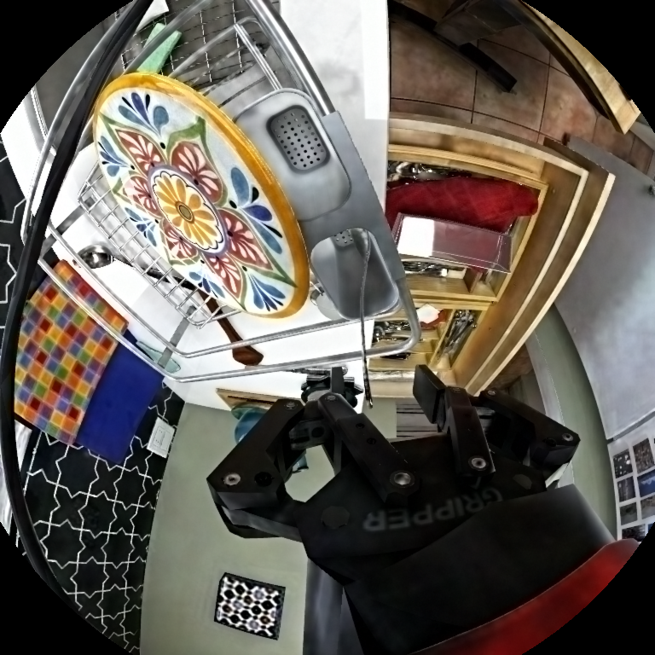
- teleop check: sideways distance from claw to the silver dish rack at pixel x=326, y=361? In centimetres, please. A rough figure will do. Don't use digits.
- left three centimetres
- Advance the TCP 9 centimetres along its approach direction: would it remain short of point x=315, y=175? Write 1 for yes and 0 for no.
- 0
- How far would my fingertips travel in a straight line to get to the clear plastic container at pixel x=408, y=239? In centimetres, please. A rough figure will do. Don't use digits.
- twenty-nine centimetres
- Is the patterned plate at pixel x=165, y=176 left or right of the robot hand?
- left
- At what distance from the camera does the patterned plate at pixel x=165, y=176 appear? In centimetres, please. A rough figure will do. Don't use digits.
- sixteen centimetres
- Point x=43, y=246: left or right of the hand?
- left
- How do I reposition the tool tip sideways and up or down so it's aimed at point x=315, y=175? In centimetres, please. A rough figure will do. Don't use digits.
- left four centimetres; up fourteen centimetres
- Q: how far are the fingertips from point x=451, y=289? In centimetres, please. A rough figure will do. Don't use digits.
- forty-four centimetres
